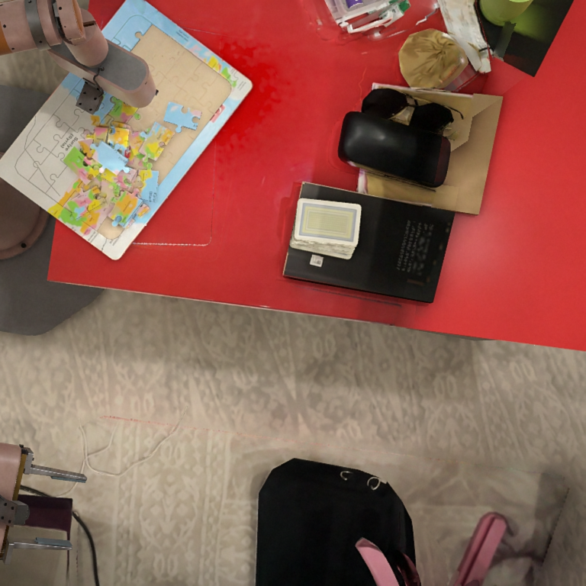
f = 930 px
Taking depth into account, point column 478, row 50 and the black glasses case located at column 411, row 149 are 0.19m apart.
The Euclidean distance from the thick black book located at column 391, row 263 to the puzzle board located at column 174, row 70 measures 0.42m.
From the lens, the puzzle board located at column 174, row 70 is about 1.34m away.
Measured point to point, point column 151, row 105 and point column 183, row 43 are 0.10m apart.
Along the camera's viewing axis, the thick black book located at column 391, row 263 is 1.31m out.
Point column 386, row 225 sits 1.31m from the camera.
